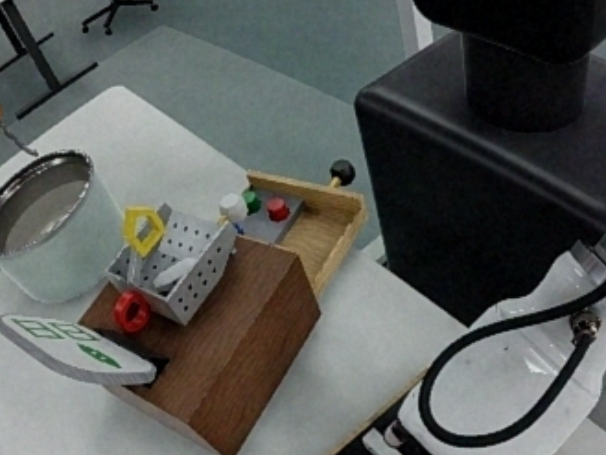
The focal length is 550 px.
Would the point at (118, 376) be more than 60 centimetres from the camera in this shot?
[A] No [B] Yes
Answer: A
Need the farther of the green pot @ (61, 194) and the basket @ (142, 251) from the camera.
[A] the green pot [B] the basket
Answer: A
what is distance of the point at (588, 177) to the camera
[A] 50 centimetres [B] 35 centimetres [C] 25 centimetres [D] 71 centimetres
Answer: A
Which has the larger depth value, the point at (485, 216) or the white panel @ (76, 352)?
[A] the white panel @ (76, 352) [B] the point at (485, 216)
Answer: B
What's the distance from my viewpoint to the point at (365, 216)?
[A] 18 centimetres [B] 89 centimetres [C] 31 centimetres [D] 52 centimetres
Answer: D
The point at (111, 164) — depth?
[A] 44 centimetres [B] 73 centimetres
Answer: B
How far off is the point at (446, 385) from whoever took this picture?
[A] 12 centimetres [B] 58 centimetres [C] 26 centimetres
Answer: C
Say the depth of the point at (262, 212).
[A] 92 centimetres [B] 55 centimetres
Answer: B
